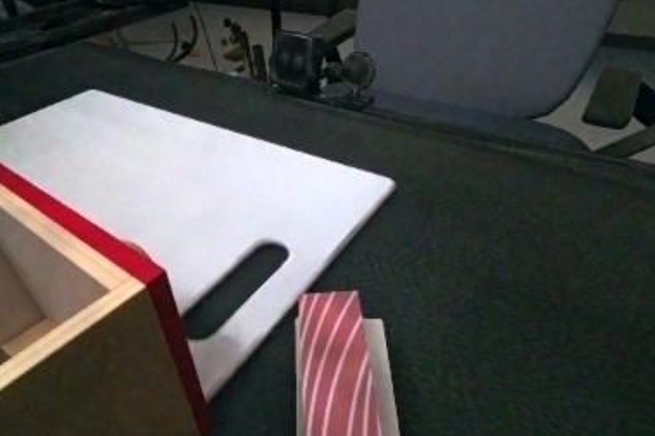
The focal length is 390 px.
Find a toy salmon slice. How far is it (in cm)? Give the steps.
Position in the image: (331, 405)
Opposite edges: (303, 396), (373, 391)
Span in the image = √((373 - 303)² + (396 - 391)²) = 70 px
Real span ≈ 2.4 cm
Depth = focal length × real span / span in the image = 390 × 2.4 / 70 = 13.4 cm
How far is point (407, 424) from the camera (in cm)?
15.7
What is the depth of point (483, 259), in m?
0.220
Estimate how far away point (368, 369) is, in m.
0.137
